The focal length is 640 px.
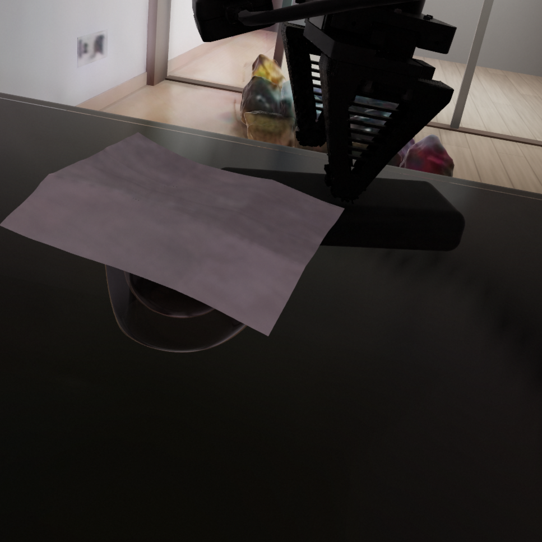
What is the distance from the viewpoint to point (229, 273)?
23.6cm

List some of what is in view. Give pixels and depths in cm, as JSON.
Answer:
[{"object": "white tissue", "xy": [241, 244], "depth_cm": 24.5}]

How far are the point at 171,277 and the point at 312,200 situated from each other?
97 mm

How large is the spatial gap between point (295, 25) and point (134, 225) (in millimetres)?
231

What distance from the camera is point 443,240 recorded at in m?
0.400

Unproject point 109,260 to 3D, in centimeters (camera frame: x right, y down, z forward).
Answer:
(-5.9, -0.4, 23.4)

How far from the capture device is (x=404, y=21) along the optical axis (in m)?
0.313

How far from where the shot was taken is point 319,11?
268 mm

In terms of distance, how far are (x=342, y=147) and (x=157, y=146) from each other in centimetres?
9.6

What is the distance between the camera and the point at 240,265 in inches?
9.42

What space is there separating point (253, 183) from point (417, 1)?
5.38 inches

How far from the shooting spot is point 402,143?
33.9 centimetres

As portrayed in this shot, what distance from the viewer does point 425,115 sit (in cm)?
32.6

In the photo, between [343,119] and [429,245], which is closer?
[343,119]

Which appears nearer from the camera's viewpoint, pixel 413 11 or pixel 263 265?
pixel 263 265

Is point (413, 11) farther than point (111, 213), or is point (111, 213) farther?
point (413, 11)

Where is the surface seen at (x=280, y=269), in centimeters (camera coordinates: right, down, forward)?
(0.4, 0.0, 24.1)

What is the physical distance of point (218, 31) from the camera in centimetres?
34.0
